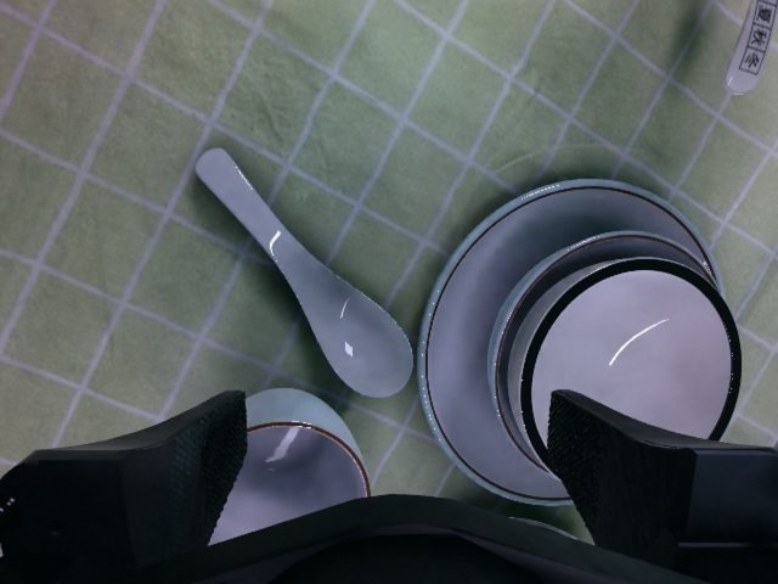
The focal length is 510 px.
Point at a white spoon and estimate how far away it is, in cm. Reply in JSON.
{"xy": [743, 78], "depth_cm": 23.4}
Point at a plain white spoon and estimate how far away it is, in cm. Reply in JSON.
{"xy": [378, 368], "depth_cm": 25.3}
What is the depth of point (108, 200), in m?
0.235
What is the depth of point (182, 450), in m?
0.119
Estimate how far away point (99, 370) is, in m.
0.246
